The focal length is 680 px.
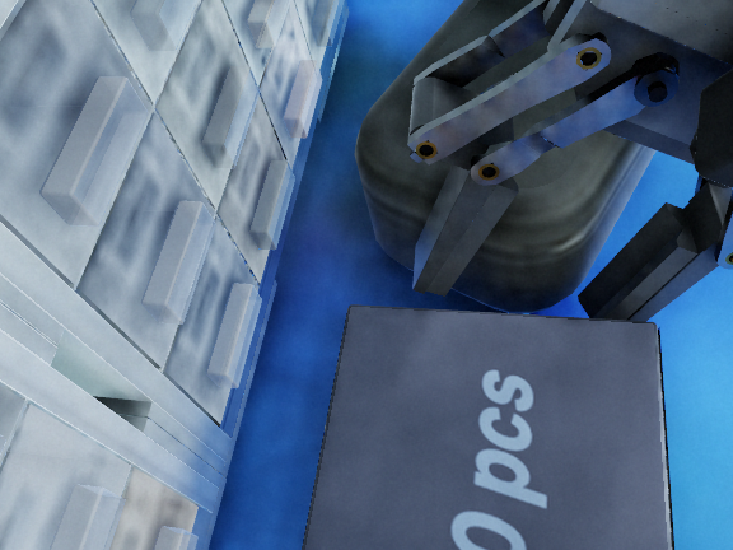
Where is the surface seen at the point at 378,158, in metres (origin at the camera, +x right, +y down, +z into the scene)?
(0.005, -0.044, 0.256)

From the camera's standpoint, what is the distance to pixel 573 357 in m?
0.22

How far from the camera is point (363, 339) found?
0.24 meters

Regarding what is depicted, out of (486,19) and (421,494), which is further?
(486,19)

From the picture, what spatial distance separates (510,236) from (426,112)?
65 millimetres

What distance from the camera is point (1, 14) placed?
0.15m

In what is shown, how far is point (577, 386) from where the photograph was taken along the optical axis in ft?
0.71

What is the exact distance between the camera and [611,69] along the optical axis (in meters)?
0.17

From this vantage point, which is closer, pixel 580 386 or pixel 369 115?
pixel 580 386

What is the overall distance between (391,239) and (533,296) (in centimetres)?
6.3

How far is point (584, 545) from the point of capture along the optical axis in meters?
0.19

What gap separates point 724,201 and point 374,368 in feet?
0.42

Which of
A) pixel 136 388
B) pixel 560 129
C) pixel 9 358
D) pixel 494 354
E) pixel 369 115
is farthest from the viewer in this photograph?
pixel 369 115

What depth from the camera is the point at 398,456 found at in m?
0.21

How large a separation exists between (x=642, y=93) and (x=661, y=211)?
0.07m

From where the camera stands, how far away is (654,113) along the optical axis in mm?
178

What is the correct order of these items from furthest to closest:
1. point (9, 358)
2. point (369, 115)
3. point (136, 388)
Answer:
1. point (369, 115)
2. point (136, 388)
3. point (9, 358)

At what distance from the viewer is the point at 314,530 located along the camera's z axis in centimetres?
20.8

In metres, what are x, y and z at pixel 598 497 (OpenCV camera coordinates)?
(0.068, 0.065, 0.199)

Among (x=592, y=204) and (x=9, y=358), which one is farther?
(x=592, y=204)

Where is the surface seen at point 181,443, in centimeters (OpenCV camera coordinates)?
(-6.3, 5.8, 23.7)

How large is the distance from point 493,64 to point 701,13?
6.3 cm

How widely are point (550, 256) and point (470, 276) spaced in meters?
0.04
